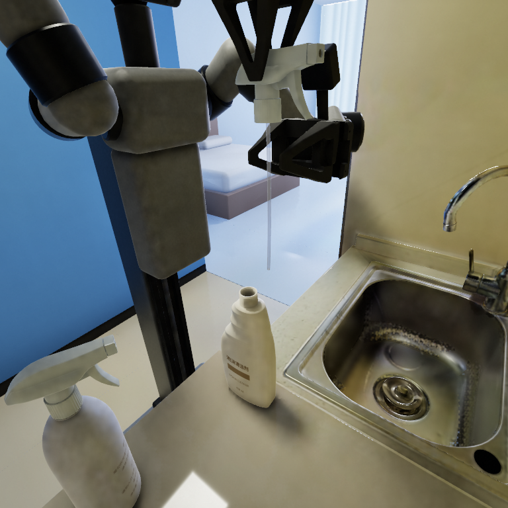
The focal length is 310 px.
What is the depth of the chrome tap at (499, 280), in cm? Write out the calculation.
Actual size ≈ 12.3 cm
Edges: (487, 312), (507, 261)
Apparent size = √((507 - 487)² + (312 - 261)²) = 55 px
Distance from the camera = focal length · actual size / apparent size = 310 · 12.3 / 55 = 69.3 cm
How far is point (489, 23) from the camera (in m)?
0.607
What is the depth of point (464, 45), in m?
0.642
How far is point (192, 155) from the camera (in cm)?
65.4
